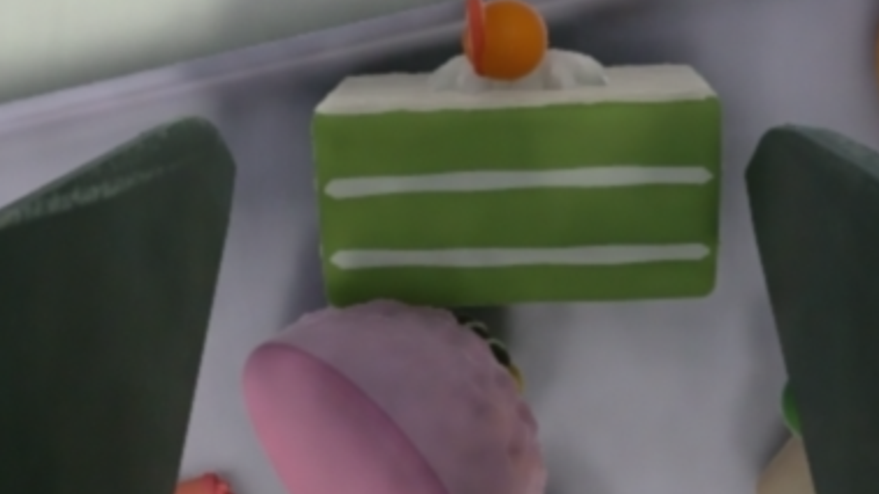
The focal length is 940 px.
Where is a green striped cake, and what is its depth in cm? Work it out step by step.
Position in the image: (564, 212)
Edges: (313, 153), (721, 141)
Size in pixels = sqrt((721 - 313)**2 + (153 - 141)**2) = 408 px
Physical size ~ 6.4 cm
Depth = focal length * physical size / size in pixels = 940 * 6.4 / 408 = 14.7 cm
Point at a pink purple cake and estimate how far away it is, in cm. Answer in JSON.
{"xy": [458, 485], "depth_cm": 13.5}
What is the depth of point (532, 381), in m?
0.18
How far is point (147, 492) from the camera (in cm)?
11.9
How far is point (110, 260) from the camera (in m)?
0.11
